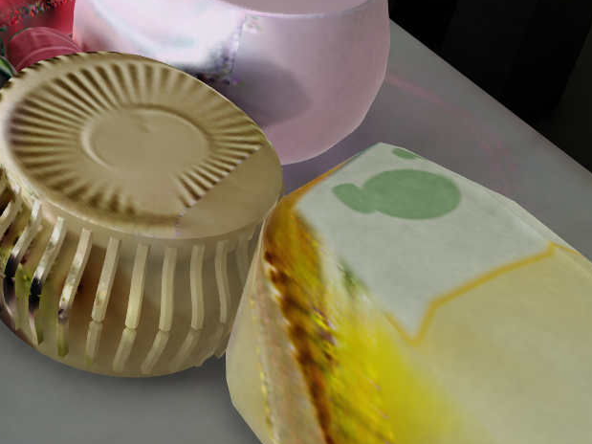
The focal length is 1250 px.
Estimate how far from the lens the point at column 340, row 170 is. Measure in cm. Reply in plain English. The depth of the point at column 340, row 170 is 27.2 centimetres.
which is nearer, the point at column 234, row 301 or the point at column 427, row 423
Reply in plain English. Weighing the point at column 234, row 301 against the point at column 427, row 423 for camera distance, the nearer is the point at column 427, row 423.
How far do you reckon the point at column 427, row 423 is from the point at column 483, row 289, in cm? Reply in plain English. As the crow flies, the point at column 427, row 423 to the point at column 483, row 289 is 3.2 centimetres.
